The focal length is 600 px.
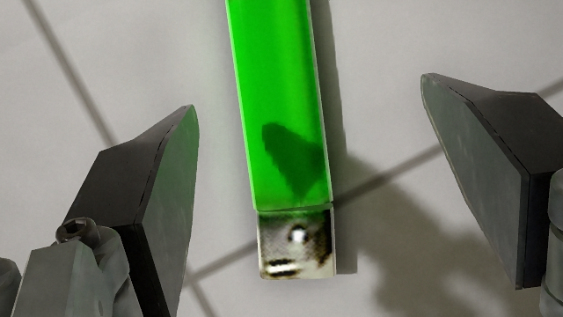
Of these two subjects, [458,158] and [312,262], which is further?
[312,262]

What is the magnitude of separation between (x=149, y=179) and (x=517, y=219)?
2.20 inches

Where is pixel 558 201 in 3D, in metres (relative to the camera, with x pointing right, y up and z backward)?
(0.035, -0.005, -0.076)

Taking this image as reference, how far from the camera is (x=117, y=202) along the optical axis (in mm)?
90

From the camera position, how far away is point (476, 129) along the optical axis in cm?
10.0

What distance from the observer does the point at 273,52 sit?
0.534 ft

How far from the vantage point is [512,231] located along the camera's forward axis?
89mm

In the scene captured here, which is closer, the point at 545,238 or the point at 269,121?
the point at 545,238

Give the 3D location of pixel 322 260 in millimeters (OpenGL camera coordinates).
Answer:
(12, -29, -169)

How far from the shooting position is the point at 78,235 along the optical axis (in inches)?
2.99

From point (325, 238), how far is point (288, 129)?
0.106ft

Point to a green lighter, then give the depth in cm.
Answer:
[276,70], 16.3 cm

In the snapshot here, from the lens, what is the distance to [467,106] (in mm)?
103

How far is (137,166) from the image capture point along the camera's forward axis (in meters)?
0.100

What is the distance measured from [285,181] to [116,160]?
71 millimetres

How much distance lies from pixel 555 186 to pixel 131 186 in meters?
0.061

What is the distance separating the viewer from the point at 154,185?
9.4cm
